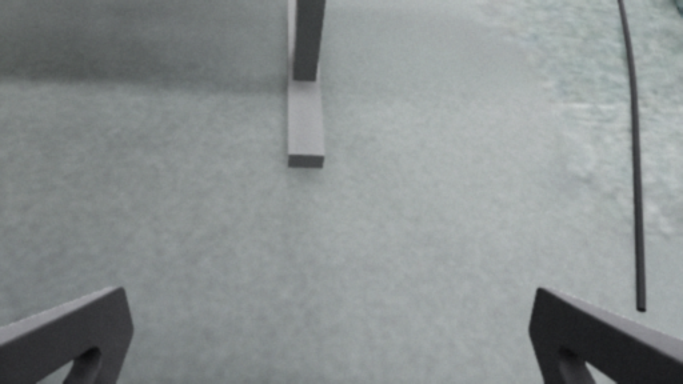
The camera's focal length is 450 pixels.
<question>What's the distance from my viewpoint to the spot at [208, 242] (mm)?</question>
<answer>563 mm</answer>
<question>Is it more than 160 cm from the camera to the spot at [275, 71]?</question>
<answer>Nope</answer>
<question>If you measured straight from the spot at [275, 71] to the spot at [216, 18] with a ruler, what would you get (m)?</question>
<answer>0.167 m</answer>
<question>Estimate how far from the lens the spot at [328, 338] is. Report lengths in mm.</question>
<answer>518 mm</answer>
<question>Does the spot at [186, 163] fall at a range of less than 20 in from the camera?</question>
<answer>Nope</answer>
